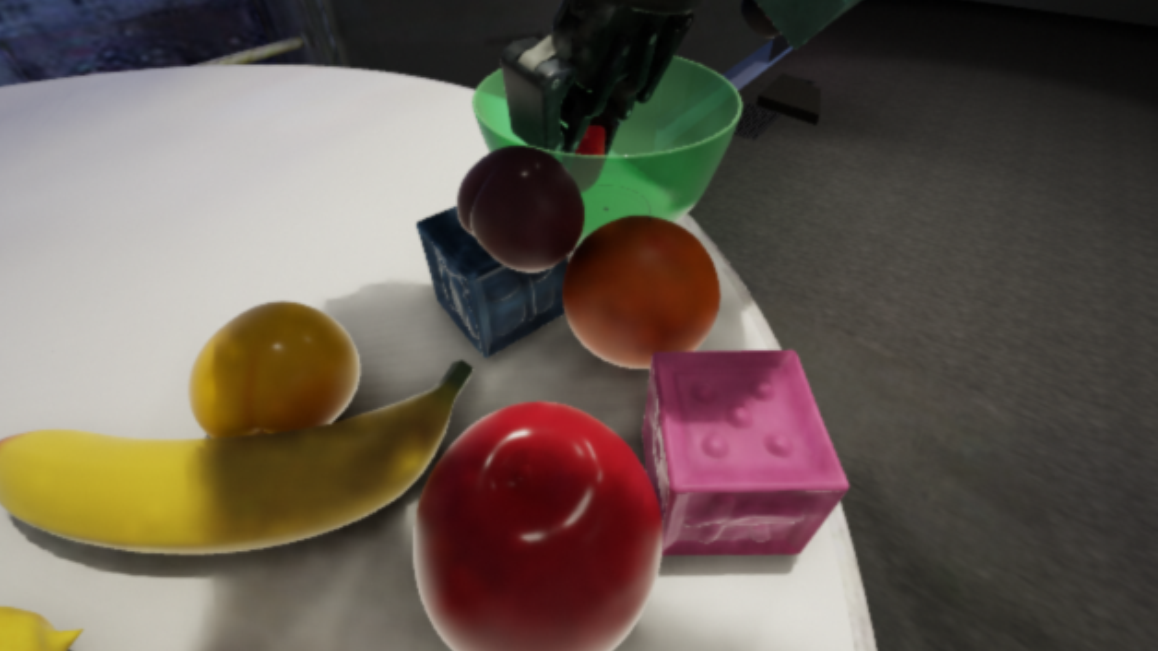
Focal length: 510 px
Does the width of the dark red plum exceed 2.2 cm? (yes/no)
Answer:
yes
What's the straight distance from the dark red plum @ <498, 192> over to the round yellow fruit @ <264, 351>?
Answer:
11 cm
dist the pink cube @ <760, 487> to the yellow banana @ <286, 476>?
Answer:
15 cm
